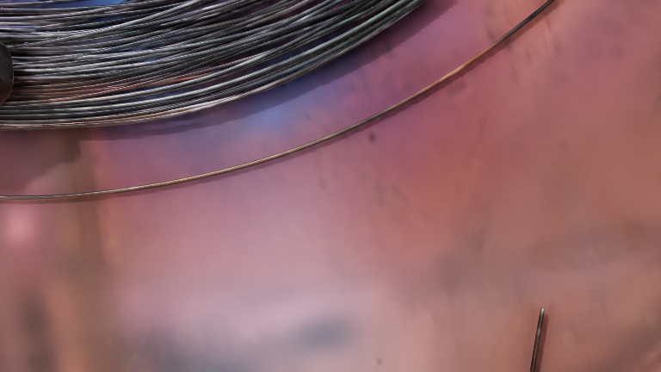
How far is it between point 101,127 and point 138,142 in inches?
0.68

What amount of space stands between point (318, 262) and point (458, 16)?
119 millimetres

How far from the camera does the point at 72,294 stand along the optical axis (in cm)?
25.8

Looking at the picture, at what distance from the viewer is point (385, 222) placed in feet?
0.854

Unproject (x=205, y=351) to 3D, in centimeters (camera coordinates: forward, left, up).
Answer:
(25.6, 5.1, -6.7)

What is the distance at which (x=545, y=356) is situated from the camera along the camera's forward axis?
0.255 metres

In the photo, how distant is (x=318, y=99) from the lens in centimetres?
26.5

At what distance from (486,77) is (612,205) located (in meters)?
0.074

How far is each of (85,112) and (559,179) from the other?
19.6 cm

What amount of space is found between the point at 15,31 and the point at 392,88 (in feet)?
0.519

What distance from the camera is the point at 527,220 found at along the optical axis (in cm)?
26.0

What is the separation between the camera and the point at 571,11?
10.53 inches

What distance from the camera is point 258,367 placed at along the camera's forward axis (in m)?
0.256

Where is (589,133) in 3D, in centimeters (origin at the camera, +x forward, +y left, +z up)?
(26.3, -10.8, 2.2)

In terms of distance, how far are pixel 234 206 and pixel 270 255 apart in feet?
0.083

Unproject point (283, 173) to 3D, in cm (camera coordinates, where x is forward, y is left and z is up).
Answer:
(26.2, 1.9, 0.5)

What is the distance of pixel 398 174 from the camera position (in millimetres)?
262

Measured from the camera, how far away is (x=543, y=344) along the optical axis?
0.256 m
